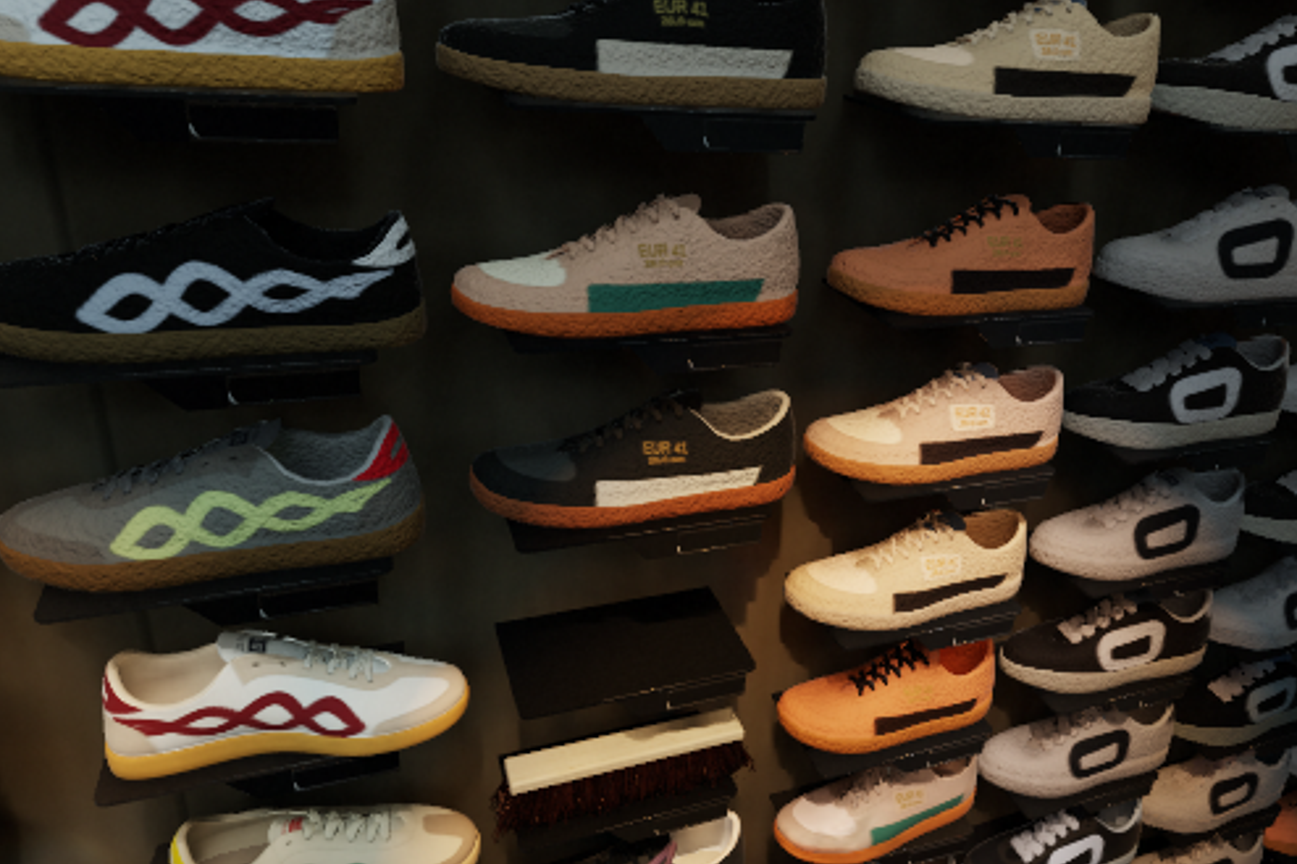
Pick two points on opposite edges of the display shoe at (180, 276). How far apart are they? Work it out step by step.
Physical size ~ 8.1 cm
Edges: (178, 226), (185, 359)
Size in pixels = sqrt((185 - 178)**2 + (359 - 226)**2) = 133 px
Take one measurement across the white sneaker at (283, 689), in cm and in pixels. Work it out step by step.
Physical size ~ 8.8 cm
Edges: (278, 635), (290, 750)
Size in pixels = sqrt((290 - 278)**2 + (750 - 635)**2) = 116 px
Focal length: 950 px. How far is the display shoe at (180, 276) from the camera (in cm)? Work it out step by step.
Depth = focal length * physical size / size in pixels = 950 * 8.1 / 133 = 57.9 cm
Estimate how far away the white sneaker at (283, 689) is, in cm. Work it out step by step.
Depth = focal length * physical size / size in pixels = 950 * 8.8 / 116 = 72.1 cm
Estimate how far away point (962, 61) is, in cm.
73.2
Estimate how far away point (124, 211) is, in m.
0.64
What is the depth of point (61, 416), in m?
0.68
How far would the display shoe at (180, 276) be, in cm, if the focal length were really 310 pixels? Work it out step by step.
Depth = focal length * physical size / size in pixels = 310 * 8.1 / 133 = 18.9 cm
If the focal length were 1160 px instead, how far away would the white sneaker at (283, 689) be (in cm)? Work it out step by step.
Depth = focal length * physical size / size in pixels = 1160 * 8.8 / 116 = 88.0 cm
